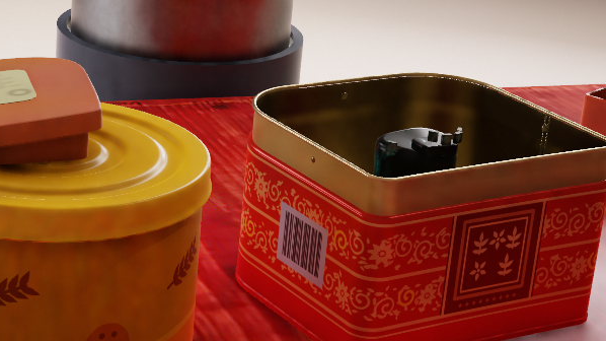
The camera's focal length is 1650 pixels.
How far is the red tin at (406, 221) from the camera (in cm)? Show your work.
True size ≈ 17.1 cm
Edges: (242, 206), (599, 239)
Size in pixels = √((599 - 242)² + (239 - 206)²) = 359 px
Distance = focal length · true size / size in pixels = 1650 · 17.1 / 359 = 78.6 cm
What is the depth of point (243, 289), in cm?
81.7
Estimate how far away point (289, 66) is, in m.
1.16
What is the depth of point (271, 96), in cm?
81.5
